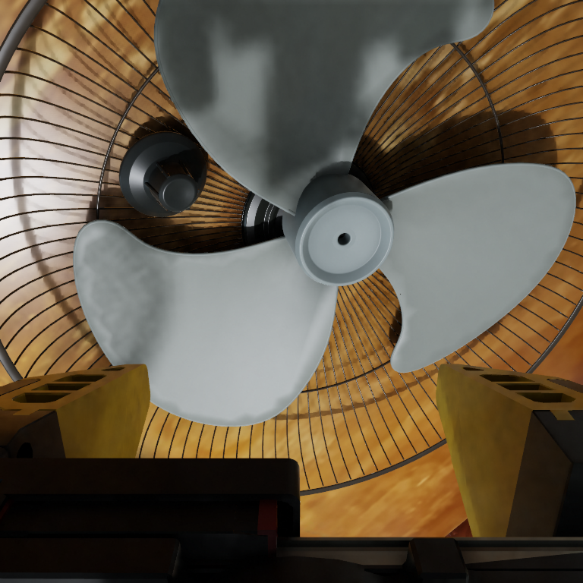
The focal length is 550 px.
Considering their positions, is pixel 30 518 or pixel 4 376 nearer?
pixel 30 518

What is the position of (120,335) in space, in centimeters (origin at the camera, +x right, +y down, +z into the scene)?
(-12.0, 3.1, 38.3)

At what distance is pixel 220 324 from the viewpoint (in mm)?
401

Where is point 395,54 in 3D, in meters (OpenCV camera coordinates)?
(0.063, -0.144, 0.332)

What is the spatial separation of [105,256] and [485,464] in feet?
0.919

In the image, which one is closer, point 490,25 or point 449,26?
point 449,26

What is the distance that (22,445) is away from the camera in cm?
10.3

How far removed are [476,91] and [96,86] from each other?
261 millimetres

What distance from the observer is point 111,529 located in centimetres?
8.0

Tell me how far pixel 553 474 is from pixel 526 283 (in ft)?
1.212

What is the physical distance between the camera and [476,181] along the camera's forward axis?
0.368 metres

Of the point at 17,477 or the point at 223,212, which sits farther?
the point at 223,212

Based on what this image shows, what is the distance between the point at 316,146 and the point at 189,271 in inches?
4.73

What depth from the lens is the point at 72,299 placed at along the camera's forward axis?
391mm

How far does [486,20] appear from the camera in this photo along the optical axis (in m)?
0.330

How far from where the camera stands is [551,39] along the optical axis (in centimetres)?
39.3

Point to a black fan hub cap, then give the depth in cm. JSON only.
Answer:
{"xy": [155, 171], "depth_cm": 33.3}

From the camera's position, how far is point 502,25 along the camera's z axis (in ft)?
1.241
